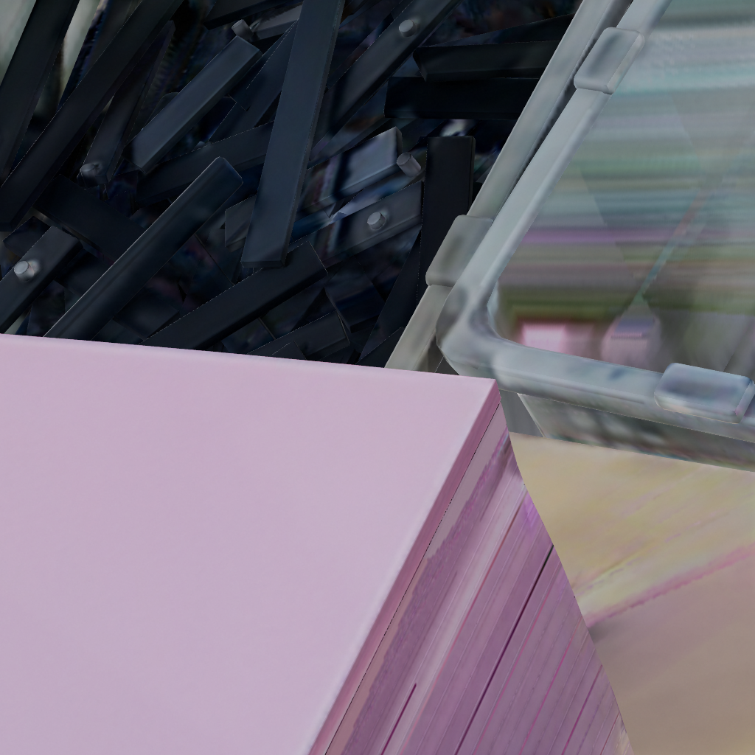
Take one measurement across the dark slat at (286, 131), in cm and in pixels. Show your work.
True size ≈ 1.9 cm
Endpoints: (272, 128), (313, 138)
Size in pixels = √((313 − 272)² + (138 − 128)²) = 42 px
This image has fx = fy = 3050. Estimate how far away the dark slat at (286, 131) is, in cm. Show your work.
Depth = focal length × true size / size in pixels = 3050 × 1.9 / 42 = 138.0 cm
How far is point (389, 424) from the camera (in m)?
0.766
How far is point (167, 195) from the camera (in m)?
1.344
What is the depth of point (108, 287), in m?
1.267
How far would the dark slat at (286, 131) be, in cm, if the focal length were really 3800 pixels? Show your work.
Depth = focal length × true size / size in pixels = 3800 × 1.9 / 42 = 171.9 cm
